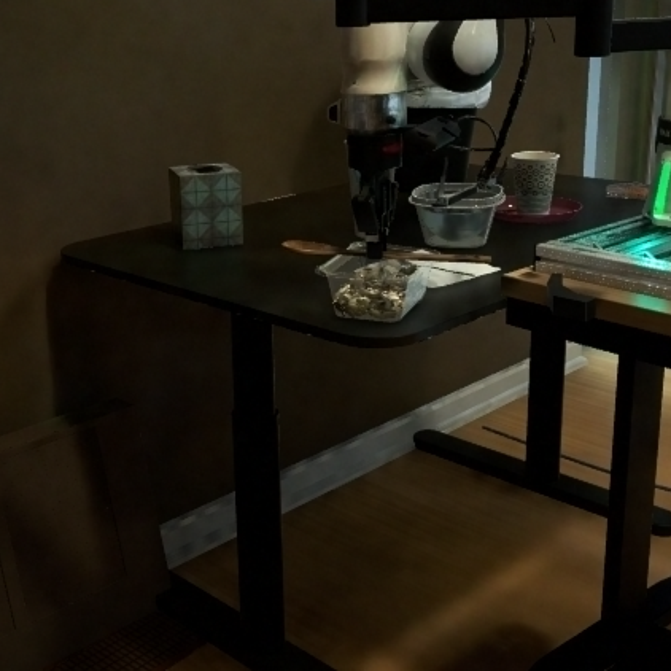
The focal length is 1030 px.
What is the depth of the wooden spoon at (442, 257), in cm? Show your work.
True span ≈ 14.7 cm
Endpoints: (383, 255), (491, 260)
Span in the image = √((491 − 383)² + (260 − 255)²) = 108 px
Distance from the camera = focal length × true span ÷ span in the image = 1030 × 14.7 ÷ 108 = 140.2 cm
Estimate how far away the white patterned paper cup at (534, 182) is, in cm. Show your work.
True span ≈ 7.2 cm
Endpoints: (513, 182), (553, 182)
Span in the image = 553 − 513 = 40 px
Distance from the camera = focal length × true span ÷ span in the image = 1030 × 7.2 ÷ 40 = 185.4 cm
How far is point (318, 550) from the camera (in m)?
2.227
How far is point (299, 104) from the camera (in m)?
2.262
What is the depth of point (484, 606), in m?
2.007
